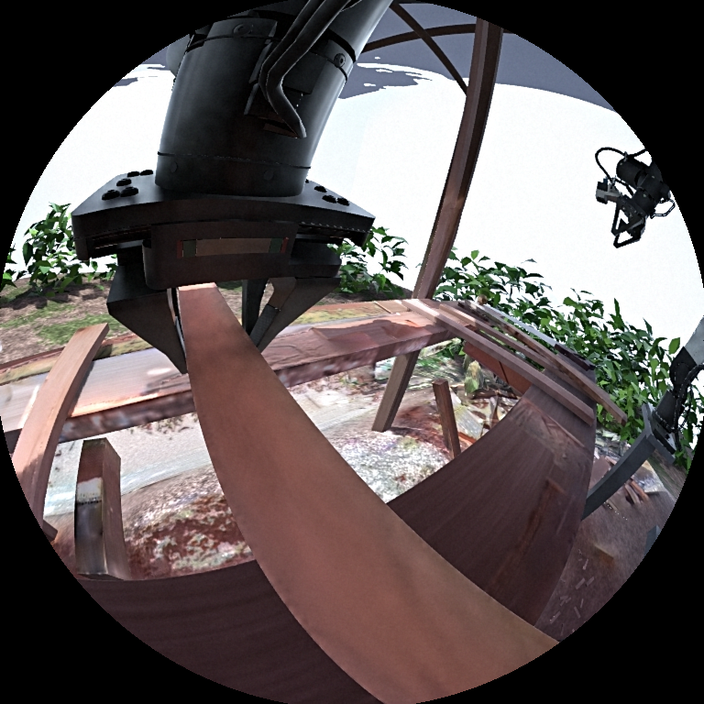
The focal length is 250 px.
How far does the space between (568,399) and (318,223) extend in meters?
0.45

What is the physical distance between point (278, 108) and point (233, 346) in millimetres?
108

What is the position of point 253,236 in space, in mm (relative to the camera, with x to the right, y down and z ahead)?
(-28, -33, 61)

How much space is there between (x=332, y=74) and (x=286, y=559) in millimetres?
124

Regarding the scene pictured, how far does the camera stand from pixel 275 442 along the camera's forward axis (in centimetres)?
7.1

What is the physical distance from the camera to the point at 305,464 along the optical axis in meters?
0.07

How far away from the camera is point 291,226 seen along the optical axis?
0.215 feet

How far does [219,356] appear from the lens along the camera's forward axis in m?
0.11

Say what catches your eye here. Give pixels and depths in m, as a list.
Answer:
- wooden slat (394,599): 0.034 m

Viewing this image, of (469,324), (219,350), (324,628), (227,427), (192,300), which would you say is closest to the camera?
(324,628)

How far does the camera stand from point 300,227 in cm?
7.6

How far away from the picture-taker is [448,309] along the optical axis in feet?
1.97

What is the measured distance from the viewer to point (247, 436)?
0.07 metres

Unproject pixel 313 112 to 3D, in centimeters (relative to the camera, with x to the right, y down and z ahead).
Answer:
(-1.1, -6.8, 4.6)

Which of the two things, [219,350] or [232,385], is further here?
[219,350]

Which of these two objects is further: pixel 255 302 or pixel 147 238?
pixel 255 302

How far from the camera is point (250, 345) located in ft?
0.40

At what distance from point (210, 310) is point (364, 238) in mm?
125
